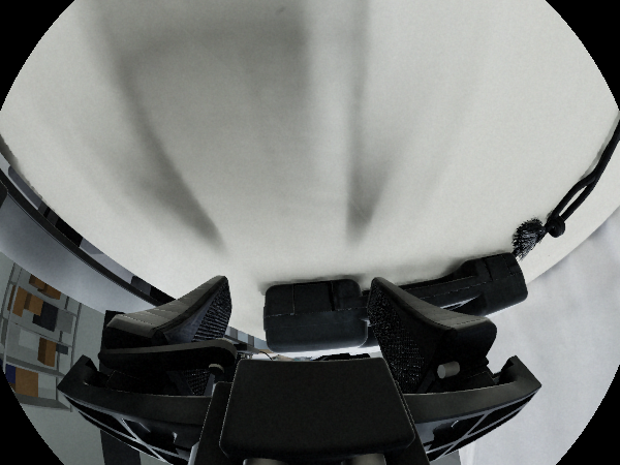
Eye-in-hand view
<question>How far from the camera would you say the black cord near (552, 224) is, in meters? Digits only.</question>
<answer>0.127</answer>
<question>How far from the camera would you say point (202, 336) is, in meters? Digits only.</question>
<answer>0.076</answer>
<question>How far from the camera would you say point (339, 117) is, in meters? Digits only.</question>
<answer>0.072</answer>
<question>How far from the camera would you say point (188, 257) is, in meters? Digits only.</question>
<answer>0.145</answer>
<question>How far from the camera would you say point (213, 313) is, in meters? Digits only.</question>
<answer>0.091</answer>
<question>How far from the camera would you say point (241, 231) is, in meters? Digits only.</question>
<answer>0.125</answer>
